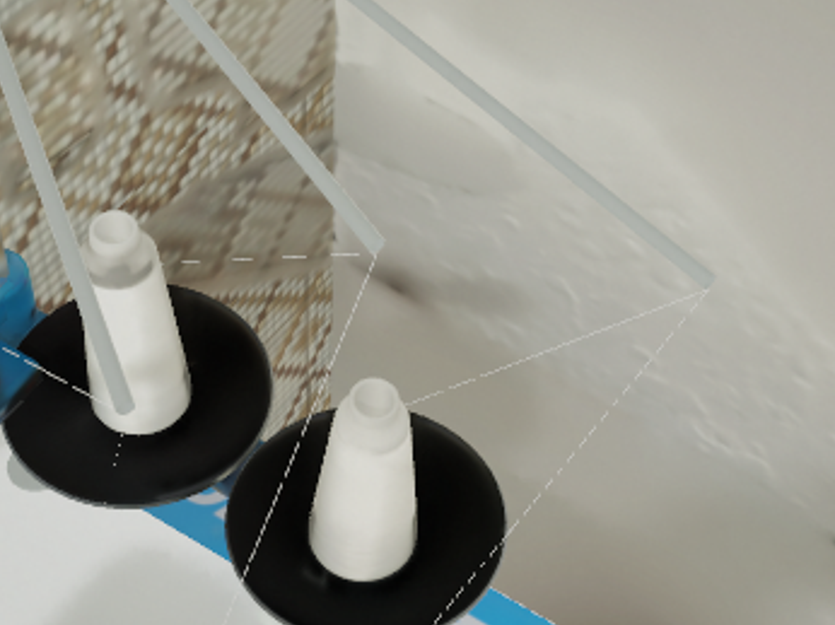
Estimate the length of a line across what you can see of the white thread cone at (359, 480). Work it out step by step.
True size ≈ 4.2 cm
Endpoints: (318, 480), (414, 480)
Apparent size = 414 − 318 = 96 px
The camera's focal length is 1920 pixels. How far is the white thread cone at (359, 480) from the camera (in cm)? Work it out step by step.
Depth = focal length × true size ÷ apparent size = 1920 × 4.2 ÷ 96 = 84.0 cm
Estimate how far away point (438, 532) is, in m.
0.90
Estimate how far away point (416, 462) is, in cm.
92.2
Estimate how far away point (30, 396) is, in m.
0.93
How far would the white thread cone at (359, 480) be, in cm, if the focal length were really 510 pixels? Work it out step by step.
Depth = focal length × true size ÷ apparent size = 510 × 4.2 ÷ 96 = 22.3 cm
